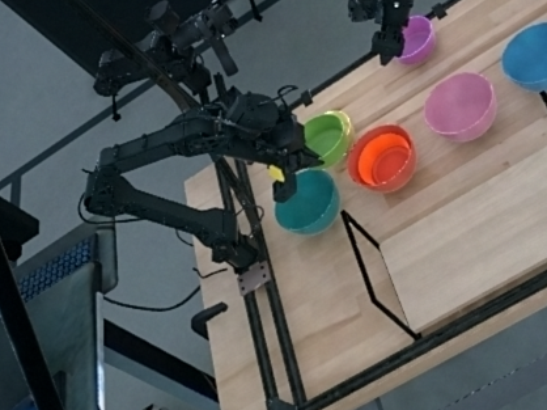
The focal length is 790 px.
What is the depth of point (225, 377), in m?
1.587
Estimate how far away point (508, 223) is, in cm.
137.9
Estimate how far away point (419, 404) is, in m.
2.267
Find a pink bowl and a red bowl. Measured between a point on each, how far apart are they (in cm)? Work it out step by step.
Pink bowl: at (458, 105), depth ≈ 162.6 cm
Red bowl: at (394, 182), depth ≈ 154.9 cm
Offset in the image plane ≈ 20.9 cm
Depth offset = 162.6 - 154.9 = 7.7 cm
Distance = sqrt(offset in the image plane^2 + depth offset^2) = sqrt(20.9^2 + 7.7^2) = 22.3 cm
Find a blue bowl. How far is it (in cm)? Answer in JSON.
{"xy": [535, 54], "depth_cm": 158.6}
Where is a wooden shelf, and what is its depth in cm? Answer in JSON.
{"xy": [482, 224], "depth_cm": 140.5}
